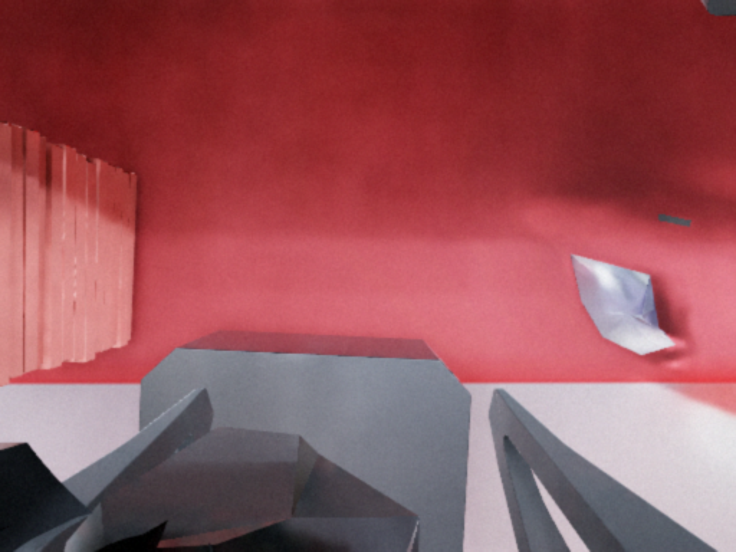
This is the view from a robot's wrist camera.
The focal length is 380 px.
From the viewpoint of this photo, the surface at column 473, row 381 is 94.3 cm away.
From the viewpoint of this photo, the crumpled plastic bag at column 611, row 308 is 91.6 cm away.
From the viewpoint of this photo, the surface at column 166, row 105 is 92.7 cm away.
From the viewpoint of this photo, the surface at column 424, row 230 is 93.6 cm away.
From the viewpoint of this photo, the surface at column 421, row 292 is 93.9 cm away.
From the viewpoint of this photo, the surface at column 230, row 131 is 92.9 cm away.
